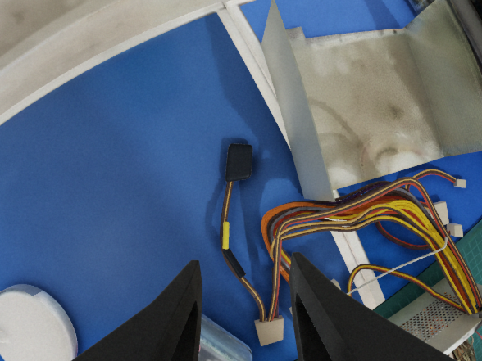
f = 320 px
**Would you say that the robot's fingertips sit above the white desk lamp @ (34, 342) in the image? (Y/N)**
Y

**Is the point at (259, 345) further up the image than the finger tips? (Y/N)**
N

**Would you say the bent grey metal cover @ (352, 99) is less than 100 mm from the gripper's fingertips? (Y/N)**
N

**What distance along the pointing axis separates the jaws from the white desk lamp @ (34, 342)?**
around 40 mm

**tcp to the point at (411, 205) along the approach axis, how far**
around 91 mm

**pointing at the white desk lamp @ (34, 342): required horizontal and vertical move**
193 mm left, 138 mm down

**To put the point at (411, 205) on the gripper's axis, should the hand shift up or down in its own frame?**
down

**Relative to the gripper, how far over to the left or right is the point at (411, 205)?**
121 mm right

